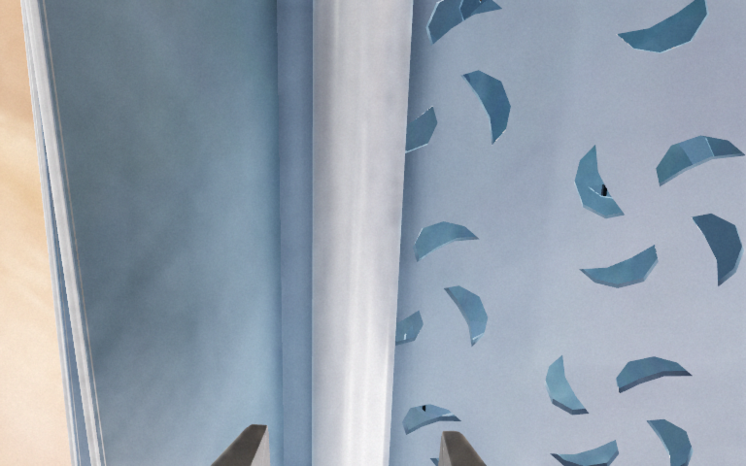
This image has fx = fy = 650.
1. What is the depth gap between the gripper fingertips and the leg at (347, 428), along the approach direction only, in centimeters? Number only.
1.4
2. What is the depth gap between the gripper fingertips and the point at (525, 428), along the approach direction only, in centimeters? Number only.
1.9
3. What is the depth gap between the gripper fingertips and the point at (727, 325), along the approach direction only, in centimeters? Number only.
1.3
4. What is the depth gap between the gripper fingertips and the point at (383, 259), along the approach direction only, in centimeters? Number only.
1.9
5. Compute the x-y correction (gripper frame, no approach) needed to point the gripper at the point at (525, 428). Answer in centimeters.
3.3 to the right; 1.1 down
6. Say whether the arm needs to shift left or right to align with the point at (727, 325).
right
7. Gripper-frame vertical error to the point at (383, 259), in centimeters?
2.7 up
